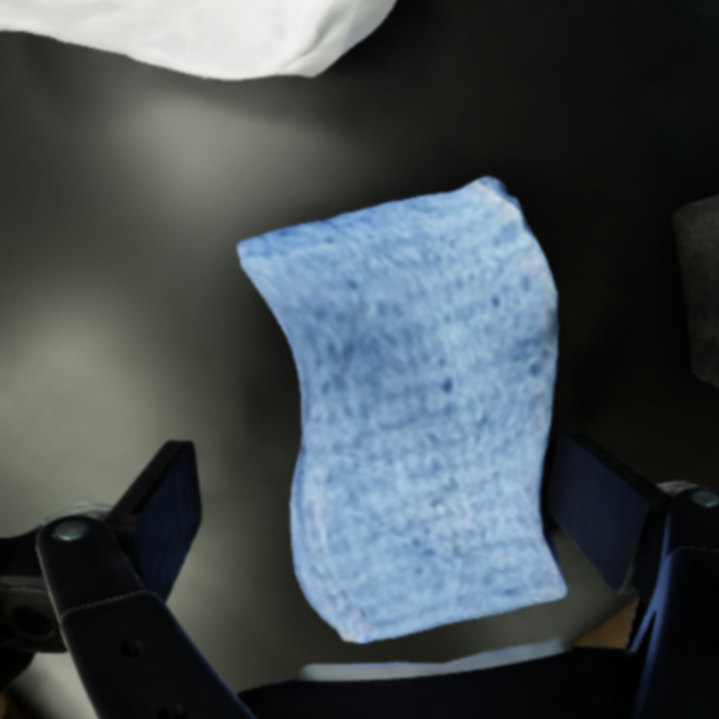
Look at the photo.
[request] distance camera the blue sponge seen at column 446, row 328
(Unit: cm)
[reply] 10.0
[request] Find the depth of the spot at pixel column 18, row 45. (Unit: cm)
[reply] 9.4
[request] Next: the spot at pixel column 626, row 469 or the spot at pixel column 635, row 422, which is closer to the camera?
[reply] spot at pixel column 626, row 469
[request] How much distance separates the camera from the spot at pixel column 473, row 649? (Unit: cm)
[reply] 15.1
